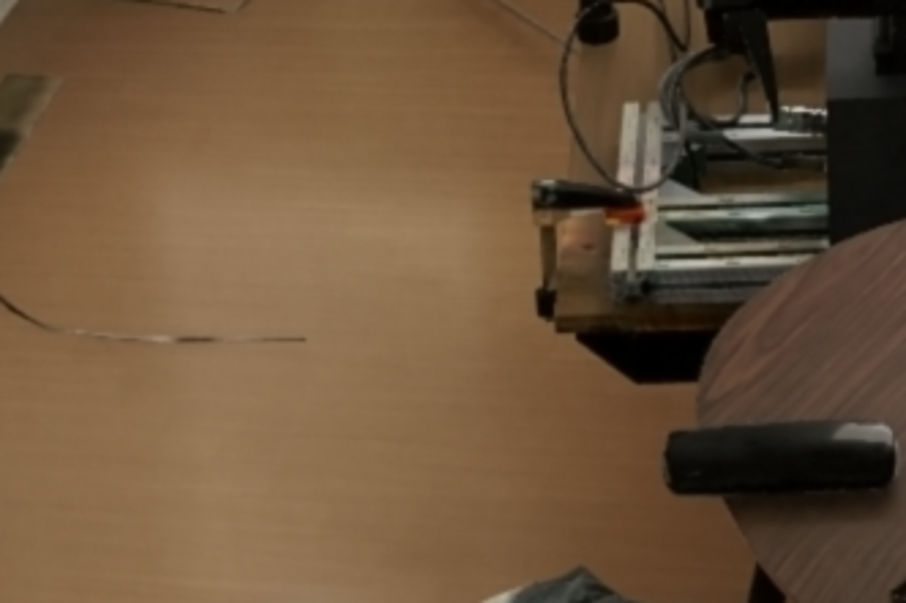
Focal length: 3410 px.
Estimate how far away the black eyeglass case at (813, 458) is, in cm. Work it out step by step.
Physical size ≈ 16.2 cm
Edges: (663, 458), (900, 458)
Size in the image = 900 - 663 = 237 px
Depth = focal length × physical size / size in the image = 3410 × 16.2 / 237 = 233.1 cm
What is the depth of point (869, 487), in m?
2.33
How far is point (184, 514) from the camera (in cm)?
405.4
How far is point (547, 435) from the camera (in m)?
4.09
